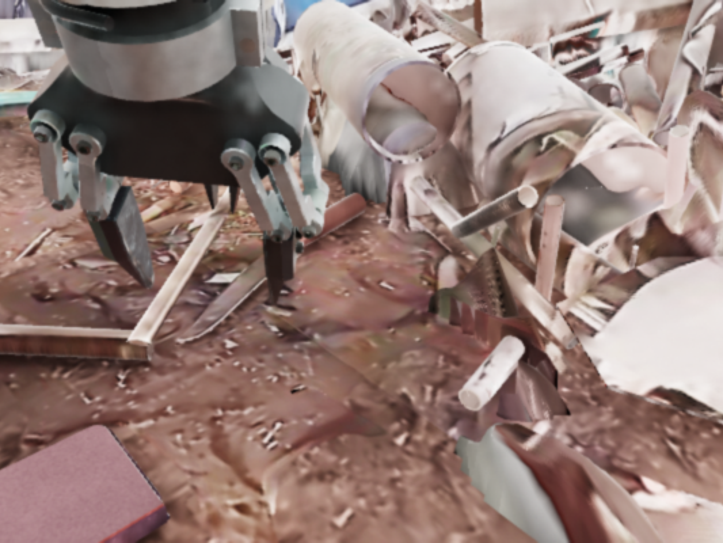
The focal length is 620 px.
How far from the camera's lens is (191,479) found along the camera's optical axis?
1.235ft

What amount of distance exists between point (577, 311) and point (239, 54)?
1.125 feet

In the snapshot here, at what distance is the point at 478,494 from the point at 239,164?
28.0 centimetres

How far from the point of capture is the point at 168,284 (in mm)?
391

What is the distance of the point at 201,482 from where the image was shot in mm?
376

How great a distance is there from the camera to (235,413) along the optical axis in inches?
16.74

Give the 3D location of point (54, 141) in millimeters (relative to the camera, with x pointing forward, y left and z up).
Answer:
(206, 104, 44)

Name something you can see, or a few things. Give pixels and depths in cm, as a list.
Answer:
- thin lath (200,247): 43.0 cm
- curved pointed strip (220,303): 51.7 cm
- large dirty grey pipe (364,60): 59.9 cm

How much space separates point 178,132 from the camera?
20.5 centimetres

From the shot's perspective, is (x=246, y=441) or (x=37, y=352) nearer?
(x=246, y=441)

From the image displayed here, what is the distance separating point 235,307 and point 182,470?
6.37 inches

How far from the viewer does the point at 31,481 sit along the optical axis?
1.128ft

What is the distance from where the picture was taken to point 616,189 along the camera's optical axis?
0.605 m

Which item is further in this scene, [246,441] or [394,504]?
[246,441]

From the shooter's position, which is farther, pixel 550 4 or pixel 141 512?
pixel 550 4

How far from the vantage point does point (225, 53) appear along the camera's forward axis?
180 millimetres

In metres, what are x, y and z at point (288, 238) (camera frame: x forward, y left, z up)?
(0.247, 0.029, 0.013)

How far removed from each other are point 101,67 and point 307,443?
298 mm
